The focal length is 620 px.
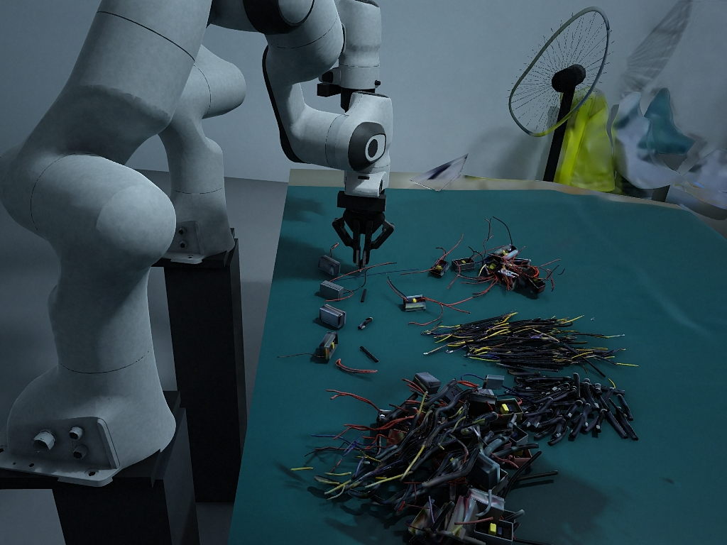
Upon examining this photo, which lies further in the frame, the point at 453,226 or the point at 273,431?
the point at 453,226

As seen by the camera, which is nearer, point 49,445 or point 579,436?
point 49,445

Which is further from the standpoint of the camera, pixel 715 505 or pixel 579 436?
pixel 579 436

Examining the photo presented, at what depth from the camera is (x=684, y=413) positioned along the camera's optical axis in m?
0.955

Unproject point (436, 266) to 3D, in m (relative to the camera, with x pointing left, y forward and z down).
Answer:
(-0.156, 1.323, -0.013)

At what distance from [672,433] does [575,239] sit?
0.706 meters

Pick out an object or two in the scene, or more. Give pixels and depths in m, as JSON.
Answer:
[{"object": "grey box", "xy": [427, 378], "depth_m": 0.902}]

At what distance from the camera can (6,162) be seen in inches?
27.13

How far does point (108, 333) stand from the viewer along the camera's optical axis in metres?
0.712

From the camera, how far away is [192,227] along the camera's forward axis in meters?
1.292

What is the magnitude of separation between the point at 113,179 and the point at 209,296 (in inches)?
30.35

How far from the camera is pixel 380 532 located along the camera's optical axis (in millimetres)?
732

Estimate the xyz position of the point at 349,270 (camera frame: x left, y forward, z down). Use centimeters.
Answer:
(3.0, 133.4, -0.5)

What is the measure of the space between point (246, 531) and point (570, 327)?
0.713m

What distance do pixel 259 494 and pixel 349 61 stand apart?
0.892m

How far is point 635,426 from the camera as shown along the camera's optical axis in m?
0.922

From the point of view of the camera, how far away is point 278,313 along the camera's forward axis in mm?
1162

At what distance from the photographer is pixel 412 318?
116.6 centimetres
